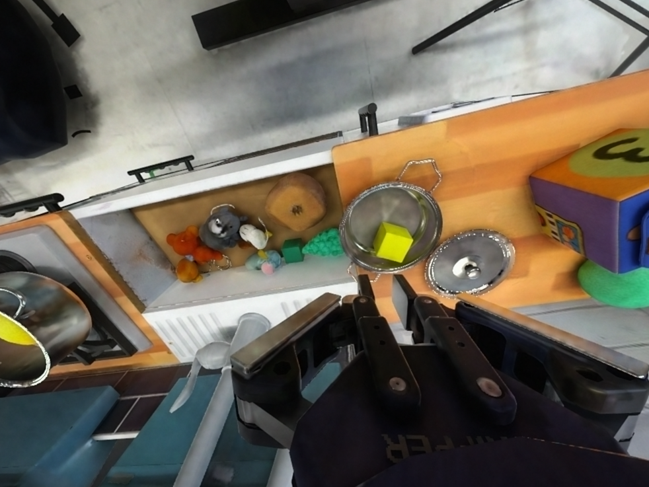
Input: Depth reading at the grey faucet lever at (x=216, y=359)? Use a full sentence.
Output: The distance from the camera to the grey faucet lever at (x=216, y=359) comes out to 11.5 in.
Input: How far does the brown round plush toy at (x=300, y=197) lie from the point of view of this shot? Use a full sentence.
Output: In this image, the depth of the brown round plush toy at (x=300, y=197) is roughly 10.9 in.
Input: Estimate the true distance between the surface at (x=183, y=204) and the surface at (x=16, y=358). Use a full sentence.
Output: The estimated distance from the surface at (x=16, y=358) to the surface at (x=183, y=204) is 10.5 in.
